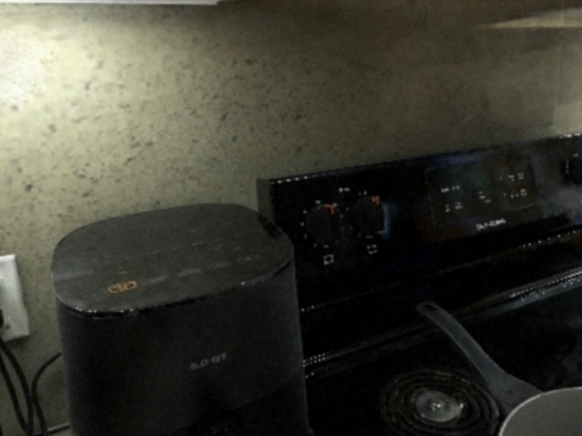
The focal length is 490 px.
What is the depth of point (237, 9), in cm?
72.1
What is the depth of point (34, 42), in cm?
61.4
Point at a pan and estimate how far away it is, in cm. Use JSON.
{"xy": [500, 389], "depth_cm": 56.2}
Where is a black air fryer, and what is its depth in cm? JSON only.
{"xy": [138, 304], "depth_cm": 45.5}
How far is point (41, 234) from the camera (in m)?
0.656
